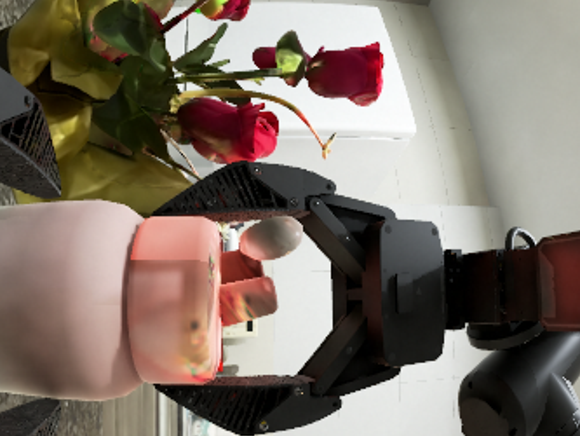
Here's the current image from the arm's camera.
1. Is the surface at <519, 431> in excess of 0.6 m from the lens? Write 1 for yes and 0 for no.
0
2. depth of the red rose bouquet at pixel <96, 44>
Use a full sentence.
From where the picture was taken, the red rose bouquet at pixel <96, 44> is about 0.282 m away.
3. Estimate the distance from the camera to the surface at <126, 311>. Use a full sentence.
The depth of the surface at <126, 311> is 0.152 m.
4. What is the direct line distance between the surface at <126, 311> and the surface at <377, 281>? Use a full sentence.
Going straight from the surface at <126, 311> to the surface at <377, 281> covers 0.128 m.
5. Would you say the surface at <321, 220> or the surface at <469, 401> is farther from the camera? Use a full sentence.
Comparing the surface at <321, 220> with the surface at <469, 401>, the object at greater depth is the surface at <469, 401>.
